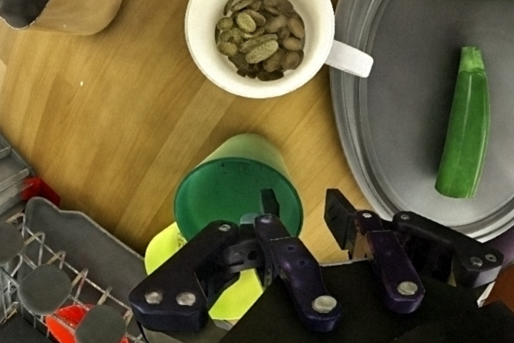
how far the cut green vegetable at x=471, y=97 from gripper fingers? ~161 mm
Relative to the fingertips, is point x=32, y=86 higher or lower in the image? Higher
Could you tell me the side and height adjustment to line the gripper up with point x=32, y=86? 265 mm to the left and 79 mm up
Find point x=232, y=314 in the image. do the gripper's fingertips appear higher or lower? Higher
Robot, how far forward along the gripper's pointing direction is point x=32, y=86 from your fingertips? ~91 mm
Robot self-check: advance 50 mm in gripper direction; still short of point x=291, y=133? Yes
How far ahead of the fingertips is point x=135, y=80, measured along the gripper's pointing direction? ~77 mm
